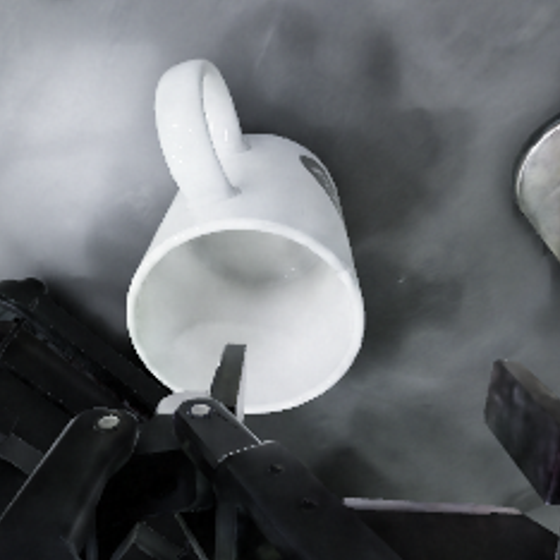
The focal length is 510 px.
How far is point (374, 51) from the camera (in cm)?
23.5
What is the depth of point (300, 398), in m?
0.20
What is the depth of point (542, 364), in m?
0.32
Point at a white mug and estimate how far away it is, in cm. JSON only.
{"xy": [297, 302], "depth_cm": 26.0}
